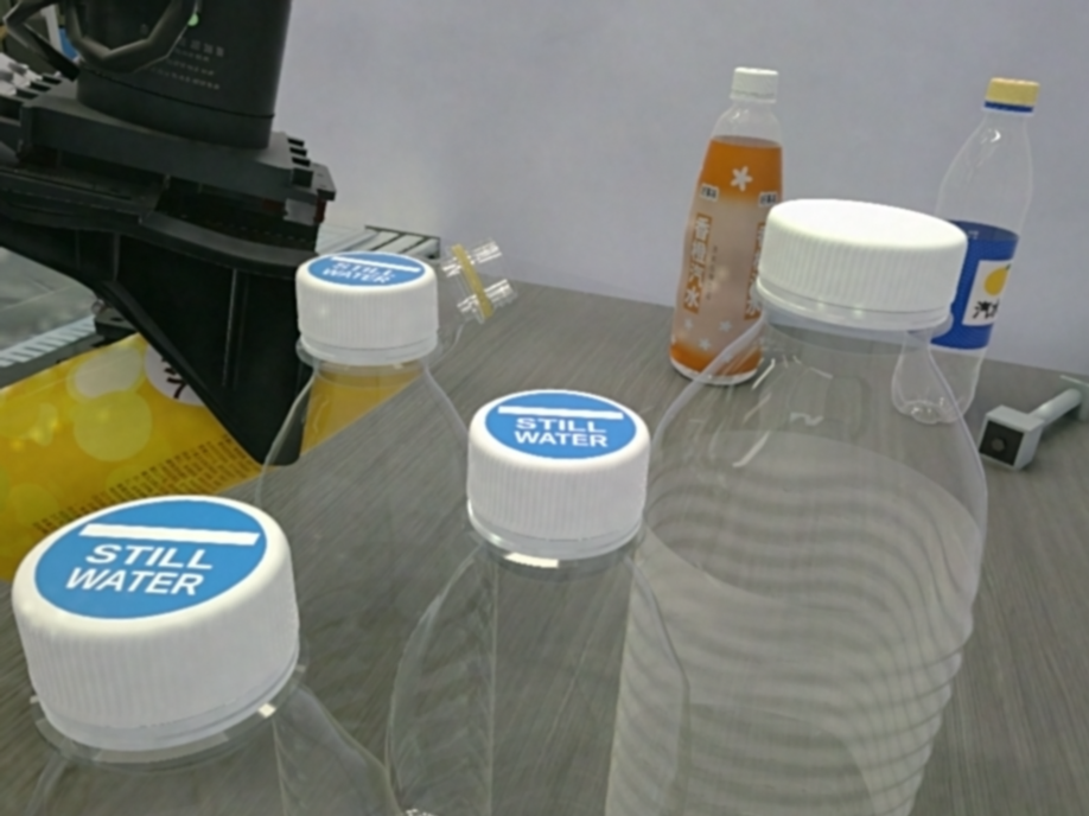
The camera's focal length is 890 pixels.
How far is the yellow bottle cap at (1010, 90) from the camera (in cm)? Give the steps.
Real size ≈ 2.9 cm
Edges: (988, 88), (1037, 94)
Size in pixels = sqrt((1037 - 988)^2 + (94 - 88)^2) = 49 px
Distance = focal length * real size / size in pixels = 890 * 2.9 / 49 = 52.7 cm
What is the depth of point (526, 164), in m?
0.917
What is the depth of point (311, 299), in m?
0.189
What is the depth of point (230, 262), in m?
0.264
